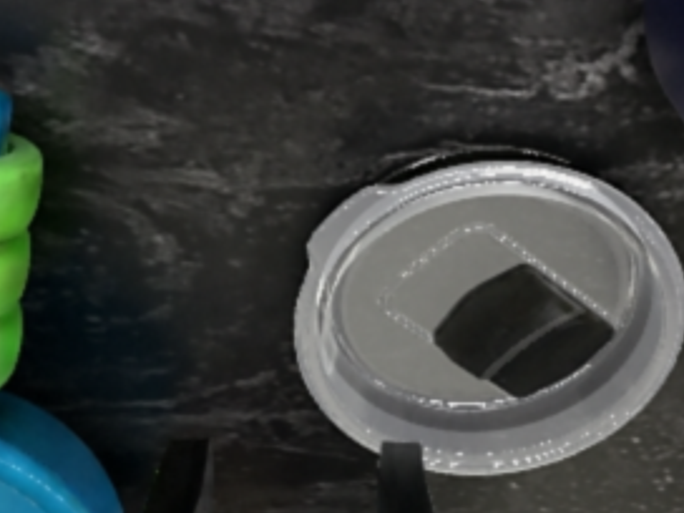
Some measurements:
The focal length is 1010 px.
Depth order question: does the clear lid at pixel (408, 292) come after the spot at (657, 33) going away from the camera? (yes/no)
yes
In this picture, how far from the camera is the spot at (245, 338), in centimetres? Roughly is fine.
26 centimetres
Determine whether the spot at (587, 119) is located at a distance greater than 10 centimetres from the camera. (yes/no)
yes
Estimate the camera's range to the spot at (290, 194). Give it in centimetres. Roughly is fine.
23 centimetres
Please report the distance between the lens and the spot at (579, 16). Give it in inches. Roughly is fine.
8 inches
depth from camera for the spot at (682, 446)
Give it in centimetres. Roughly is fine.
28 centimetres
